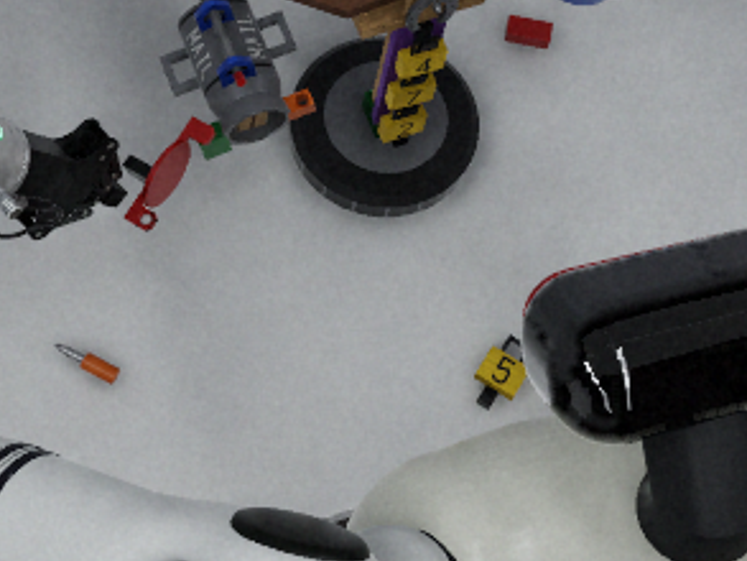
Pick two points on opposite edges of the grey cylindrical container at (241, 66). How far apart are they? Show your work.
Actual size ~ 9.6 cm
Opposite edges: (173, 94), (295, 45)
Size in pixels = sqrt((295 - 173)**2 + (94 - 45)**2) = 131 px
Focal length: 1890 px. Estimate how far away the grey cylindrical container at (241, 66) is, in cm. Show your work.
Distance from the camera = focal length * actual size / size in pixels = 1890 * 9.6 / 131 = 138.5 cm
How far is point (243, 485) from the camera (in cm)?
144.5
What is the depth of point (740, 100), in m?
1.693
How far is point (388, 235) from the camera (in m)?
1.566
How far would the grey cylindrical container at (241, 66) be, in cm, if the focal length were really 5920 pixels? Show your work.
Distance from the camera = focal length * actual size / size in pixels = 5920 * 9.6 / 131 = 433.8 cm
